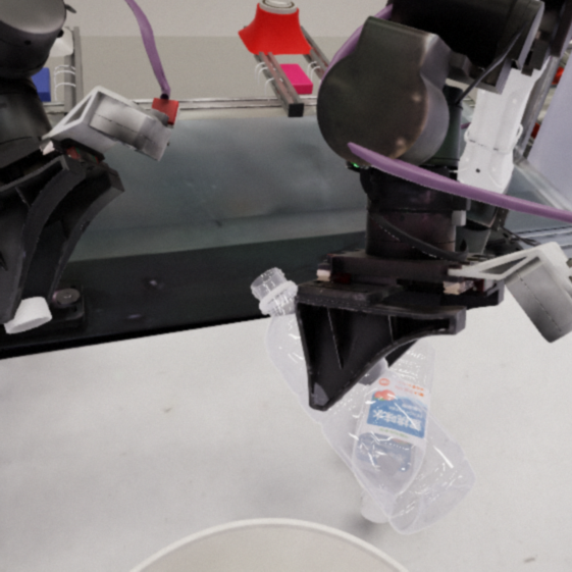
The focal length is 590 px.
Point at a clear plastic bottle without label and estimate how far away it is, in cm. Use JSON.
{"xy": [373, 435], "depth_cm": 36.7}
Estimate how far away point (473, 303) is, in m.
0.399
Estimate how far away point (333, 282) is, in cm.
37.7
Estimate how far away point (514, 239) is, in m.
0.860
